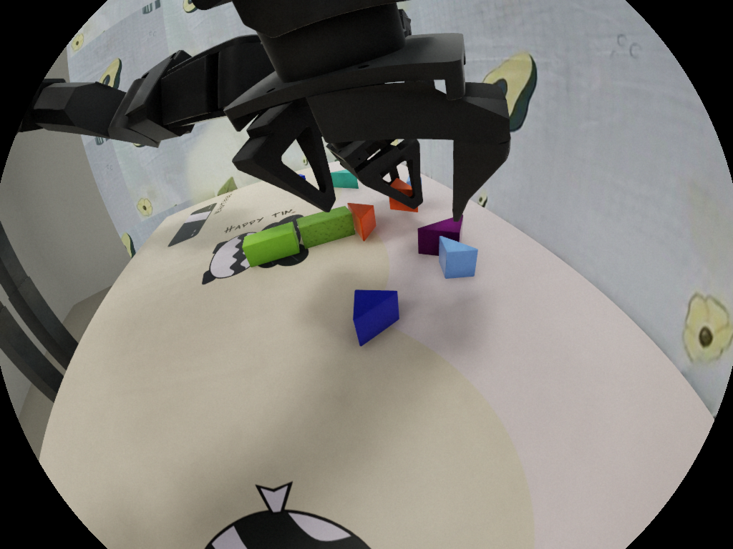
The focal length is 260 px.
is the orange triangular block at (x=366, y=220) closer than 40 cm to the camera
Yep.

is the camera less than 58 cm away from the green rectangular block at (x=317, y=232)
Yep.

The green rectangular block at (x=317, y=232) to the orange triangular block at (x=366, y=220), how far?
~5.6 cm

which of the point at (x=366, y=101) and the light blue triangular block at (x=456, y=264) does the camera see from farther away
I think the light blue triangular block at (x=456, y=264).

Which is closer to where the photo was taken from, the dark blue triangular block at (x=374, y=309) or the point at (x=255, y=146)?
The point at (x=255, y=146) is closer.

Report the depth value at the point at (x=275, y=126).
About 11.9 cm from the camera.

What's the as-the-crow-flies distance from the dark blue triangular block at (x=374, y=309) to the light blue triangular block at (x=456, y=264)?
8.6 cm

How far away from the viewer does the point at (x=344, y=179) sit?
I'd say 42.8 cm.

